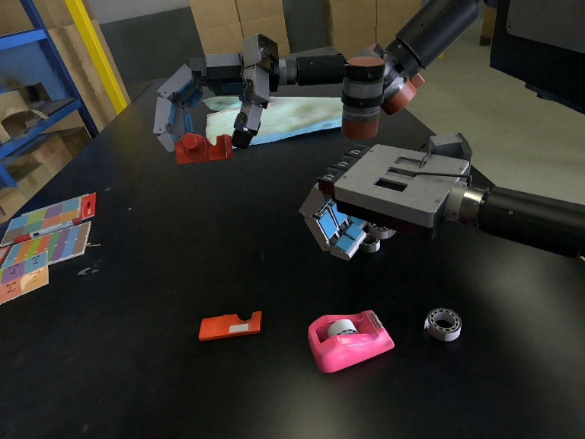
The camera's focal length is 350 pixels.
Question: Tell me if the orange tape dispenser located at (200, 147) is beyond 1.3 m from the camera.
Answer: Nope

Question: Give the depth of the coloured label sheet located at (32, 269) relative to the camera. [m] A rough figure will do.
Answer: 0.72

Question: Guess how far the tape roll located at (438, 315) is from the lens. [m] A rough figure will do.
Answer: 0.46

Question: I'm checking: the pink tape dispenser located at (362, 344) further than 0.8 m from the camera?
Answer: Nope

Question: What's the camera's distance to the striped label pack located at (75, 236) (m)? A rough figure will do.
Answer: 0.80

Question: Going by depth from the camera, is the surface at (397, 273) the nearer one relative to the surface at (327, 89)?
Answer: Yep

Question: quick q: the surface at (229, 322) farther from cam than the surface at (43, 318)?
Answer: Nope

